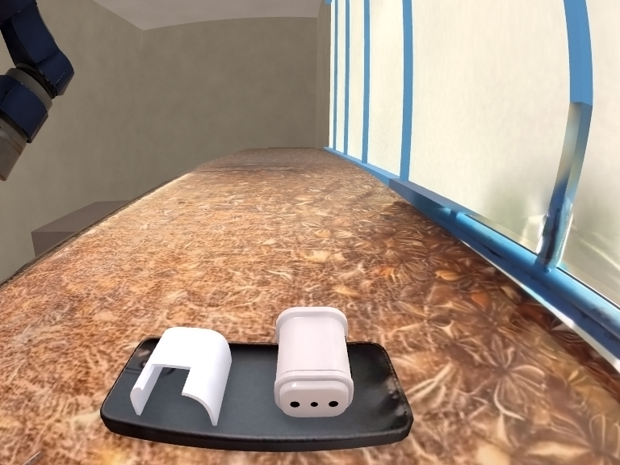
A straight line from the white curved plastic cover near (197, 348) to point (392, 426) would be 110mm long.
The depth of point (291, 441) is 128mm.
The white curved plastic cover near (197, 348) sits 156mm from the camera.
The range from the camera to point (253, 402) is 150mm.
